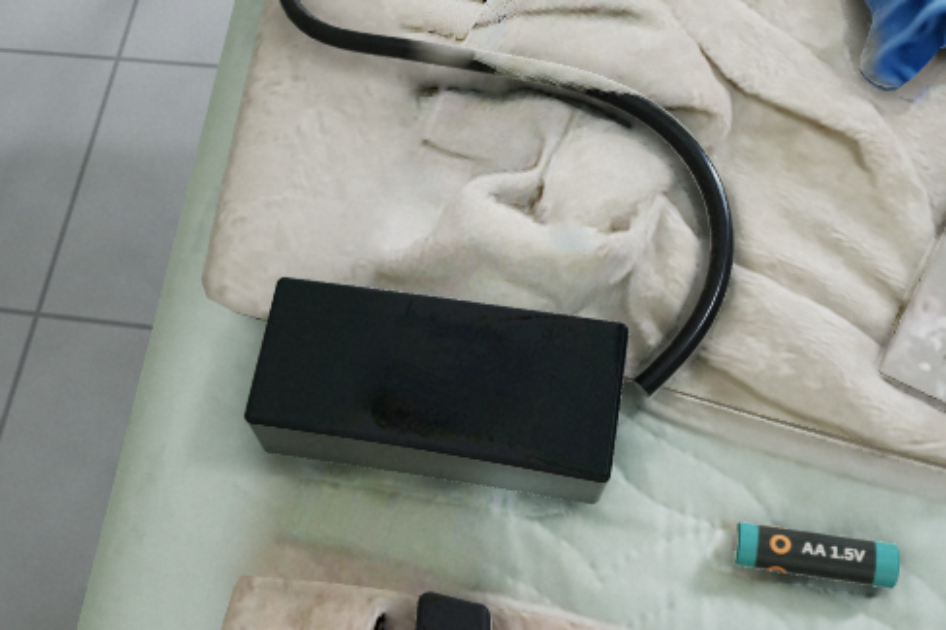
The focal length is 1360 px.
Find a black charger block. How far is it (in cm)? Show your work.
Position in the image: (543, 400)
Endpoints: (256, 363), (618, 414)
Size in pixels = √((618 - 256)² + (414 - 363)²) = 366 px
True size ≈ 12.0 cm
Depth = focal length × true size / size in pixels = 1360 × 12.0 / 366 = 44.6 cm
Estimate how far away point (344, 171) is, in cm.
52.5
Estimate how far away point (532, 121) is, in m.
0.513
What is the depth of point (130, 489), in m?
0.492
